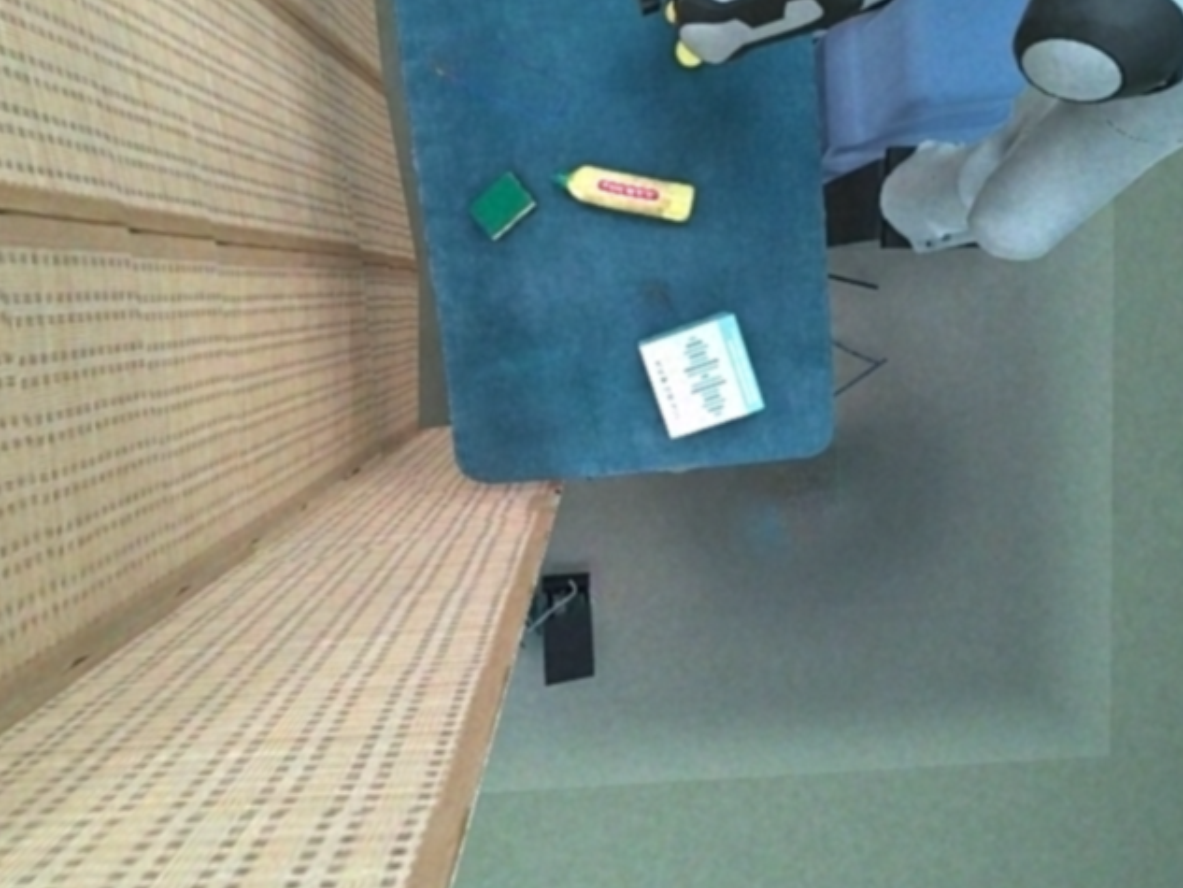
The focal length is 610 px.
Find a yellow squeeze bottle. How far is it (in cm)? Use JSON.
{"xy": [606, 193], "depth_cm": 102.3}
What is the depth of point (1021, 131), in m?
0.743
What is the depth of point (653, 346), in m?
1.018
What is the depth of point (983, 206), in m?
0.716
